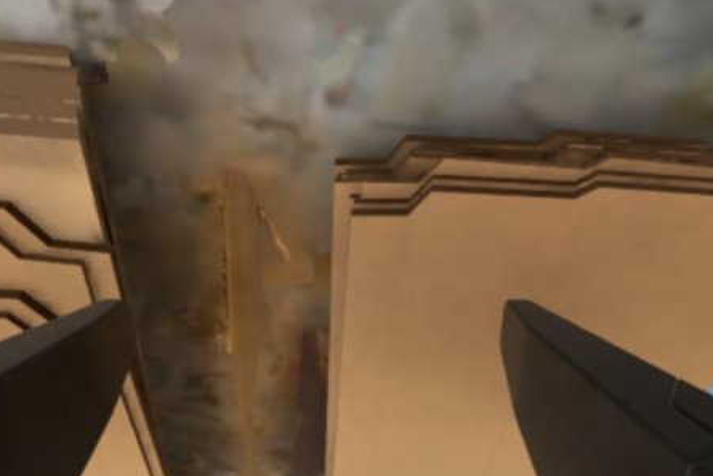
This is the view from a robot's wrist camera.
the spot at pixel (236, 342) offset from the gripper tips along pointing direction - 3.5 inches
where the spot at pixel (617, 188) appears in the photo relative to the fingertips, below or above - Above
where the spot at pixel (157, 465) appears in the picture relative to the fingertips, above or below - Below
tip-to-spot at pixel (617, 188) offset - Right by 2.7 inches, up by 0.1 inches, forward by 1.8 inches
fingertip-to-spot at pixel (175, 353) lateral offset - Left by 2.5 inches
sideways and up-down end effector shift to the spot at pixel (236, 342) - Left by 1.5 inches, down by 3.2 inches
